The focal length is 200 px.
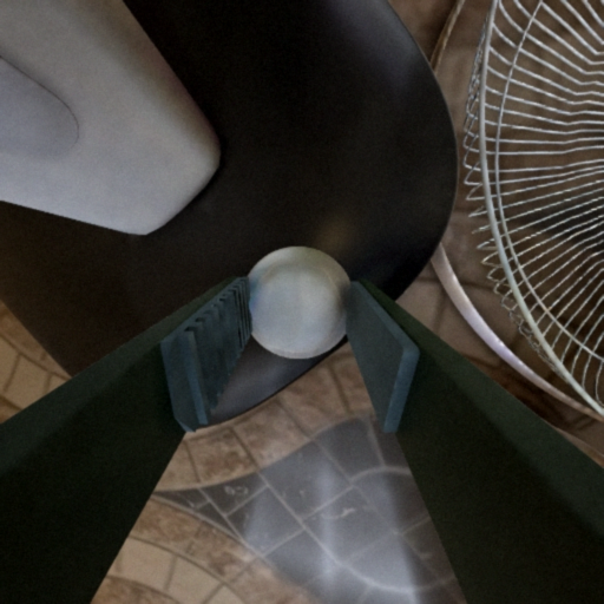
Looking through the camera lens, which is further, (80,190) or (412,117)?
(412,117)

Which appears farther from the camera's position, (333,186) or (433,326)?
(433,326)

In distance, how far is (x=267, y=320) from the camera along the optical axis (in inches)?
2.75

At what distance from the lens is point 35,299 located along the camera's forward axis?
5.67 inches

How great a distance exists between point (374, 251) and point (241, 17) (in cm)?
15.2

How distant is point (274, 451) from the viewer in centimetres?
18.5

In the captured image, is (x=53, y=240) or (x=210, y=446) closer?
(x=53, y=240)

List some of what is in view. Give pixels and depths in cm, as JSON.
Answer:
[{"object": "white wire fan cage", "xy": [481, 89], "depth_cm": 9.3}, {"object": "white plastic round cap", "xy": [281, 291], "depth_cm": 6.8}]

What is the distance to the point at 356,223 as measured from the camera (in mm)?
120

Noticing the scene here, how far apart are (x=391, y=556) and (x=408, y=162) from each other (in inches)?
13.08

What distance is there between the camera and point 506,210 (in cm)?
14.8

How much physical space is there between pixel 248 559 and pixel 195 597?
81 mm

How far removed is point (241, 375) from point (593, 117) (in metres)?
0.306

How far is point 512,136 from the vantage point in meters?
0.142

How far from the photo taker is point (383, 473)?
0.585 ft

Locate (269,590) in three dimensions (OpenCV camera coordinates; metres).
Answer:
(-0.033, 0.296, 0.202)

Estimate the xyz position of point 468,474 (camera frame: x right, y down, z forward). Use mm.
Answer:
(21, 22, 25)

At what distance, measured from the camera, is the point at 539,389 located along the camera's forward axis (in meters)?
0.160
